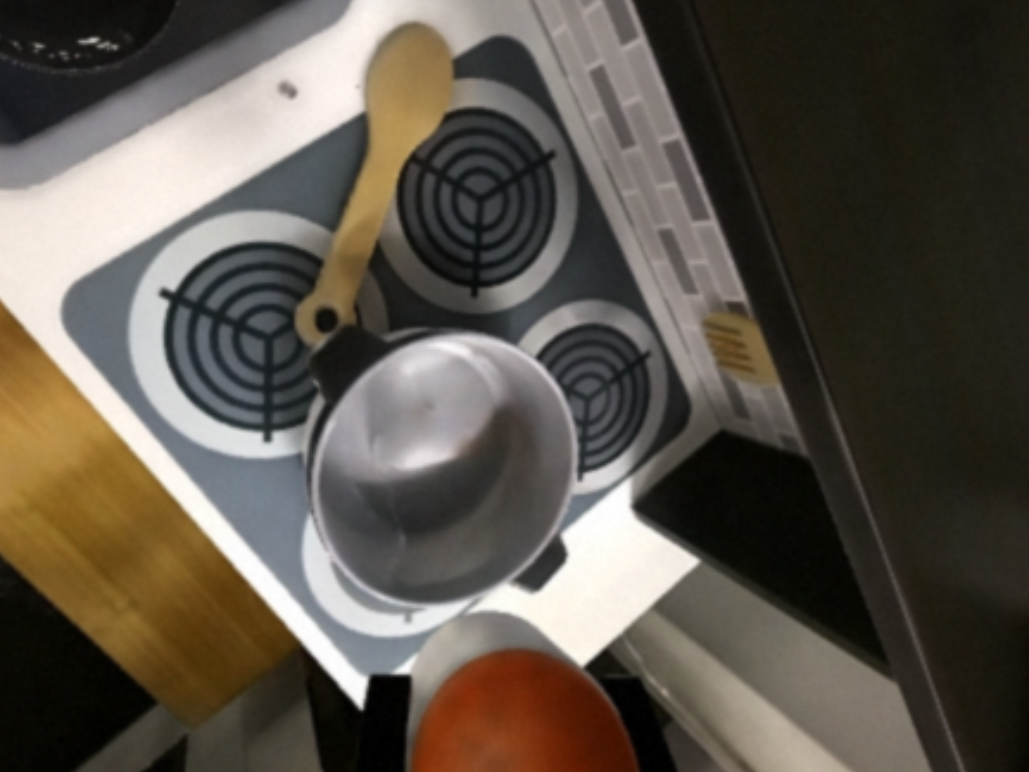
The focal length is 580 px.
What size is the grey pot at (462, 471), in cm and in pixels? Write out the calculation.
Physical size ≈ 12.6 cm
Edge pixels: (435, 607), (444, 328)
Size in pixels = sqrt((444 - 435)^2 + (607 - 328)^2) = 279 px
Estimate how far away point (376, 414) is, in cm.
29.4
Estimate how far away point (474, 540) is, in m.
0.30
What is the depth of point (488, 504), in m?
0.32
